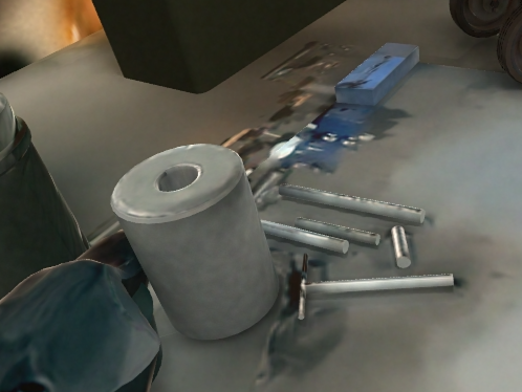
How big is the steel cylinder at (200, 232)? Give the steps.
Physical span ≈ 26.5 cm
Edges: (161, 153), (248, 327)
Apparent span = √((248 − 161)² + (327 − 153)²) = 195 px
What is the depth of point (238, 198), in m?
0.679
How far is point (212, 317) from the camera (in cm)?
73.7
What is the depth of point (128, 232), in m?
0.671
